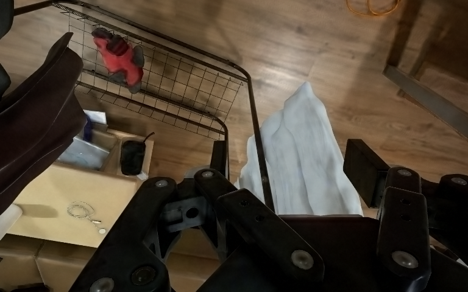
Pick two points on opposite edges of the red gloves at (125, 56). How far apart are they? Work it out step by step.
Physical span ≈ 17.3 cm
Opposite edges: (105, 65), (143, 50)
Span in pixels = √((143 - 105)² + (65 - 50)²) = 41 px
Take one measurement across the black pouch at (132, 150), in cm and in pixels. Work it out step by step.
Physical span ≈ 11.4 cm
Opposite edges: (122, 147), (144, 155)
Span in pixels = √((144 - 122)² + (155 - 147)²) = 23 px
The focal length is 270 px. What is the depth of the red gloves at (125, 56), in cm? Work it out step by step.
Distance = focal length × physical span / span in pixels = 270 × 17.3 / 41 = 113.9 cm
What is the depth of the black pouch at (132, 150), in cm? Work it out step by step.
Distance = focal length × physical span / span in pixels = 270 × 11.4 / 23 = 133.8 cm
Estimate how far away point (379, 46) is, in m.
1.297
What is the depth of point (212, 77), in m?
1.366
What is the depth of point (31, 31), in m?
1.232
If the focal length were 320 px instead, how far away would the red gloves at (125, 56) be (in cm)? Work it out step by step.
Distance = focal length × physical span / span in pixels = 320 × 17.3 / 41 = 135.0 cm
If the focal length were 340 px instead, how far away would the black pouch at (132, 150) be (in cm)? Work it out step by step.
Distance = focal length × physical span / span in pixels = 340 × 11.4 / 23 = 168.5 cm
